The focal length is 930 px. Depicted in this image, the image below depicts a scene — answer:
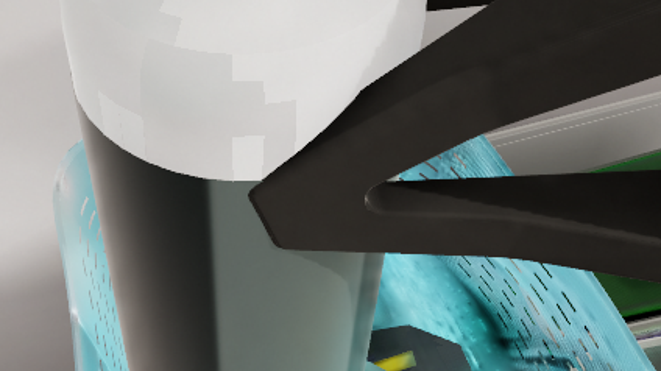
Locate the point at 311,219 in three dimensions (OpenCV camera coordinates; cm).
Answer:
(-0.3, 0.5, 12.6)

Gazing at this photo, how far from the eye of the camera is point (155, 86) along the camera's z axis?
0.364 feet

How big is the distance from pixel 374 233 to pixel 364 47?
0.028 metres

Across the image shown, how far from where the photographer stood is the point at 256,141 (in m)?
0.115

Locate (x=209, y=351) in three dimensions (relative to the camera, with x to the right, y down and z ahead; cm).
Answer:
(-2.0, 2.7, 15.3)

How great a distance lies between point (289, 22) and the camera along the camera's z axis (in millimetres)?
109

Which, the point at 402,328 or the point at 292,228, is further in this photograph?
the point at 402,328

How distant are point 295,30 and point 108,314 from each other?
29.1 centimetres

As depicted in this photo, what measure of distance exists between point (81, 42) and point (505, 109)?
53 mm

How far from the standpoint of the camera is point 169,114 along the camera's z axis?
0.371ft

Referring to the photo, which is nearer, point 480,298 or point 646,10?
point 646,10

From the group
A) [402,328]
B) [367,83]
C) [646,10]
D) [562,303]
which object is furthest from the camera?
[402,328]

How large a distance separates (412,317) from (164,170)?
0.331 m

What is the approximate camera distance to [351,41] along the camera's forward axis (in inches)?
4.42

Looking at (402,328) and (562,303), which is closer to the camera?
(562,303)

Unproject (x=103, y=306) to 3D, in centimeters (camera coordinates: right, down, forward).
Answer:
(-9.3, 5.0, 37.4)

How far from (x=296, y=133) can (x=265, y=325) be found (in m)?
0.042

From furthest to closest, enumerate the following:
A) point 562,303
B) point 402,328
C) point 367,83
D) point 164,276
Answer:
point 402,328
point 562,303
point 164,276
point 367,83

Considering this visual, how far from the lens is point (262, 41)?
0.109 meters

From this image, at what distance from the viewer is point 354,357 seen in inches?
6.86

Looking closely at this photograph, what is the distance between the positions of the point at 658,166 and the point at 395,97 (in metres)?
0.429

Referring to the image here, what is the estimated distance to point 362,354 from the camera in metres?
0.179

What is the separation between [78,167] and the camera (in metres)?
0.385
